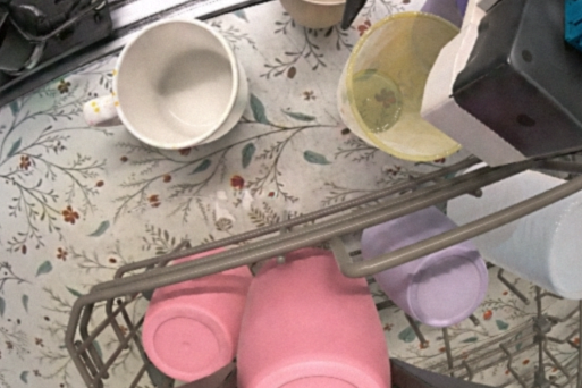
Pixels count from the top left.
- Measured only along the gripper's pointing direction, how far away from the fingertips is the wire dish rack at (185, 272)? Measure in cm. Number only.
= 3.3
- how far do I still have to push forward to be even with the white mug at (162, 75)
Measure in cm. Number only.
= 17.3
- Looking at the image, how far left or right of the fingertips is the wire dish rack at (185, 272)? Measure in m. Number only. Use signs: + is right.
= -0.065
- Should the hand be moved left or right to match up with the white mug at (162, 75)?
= left
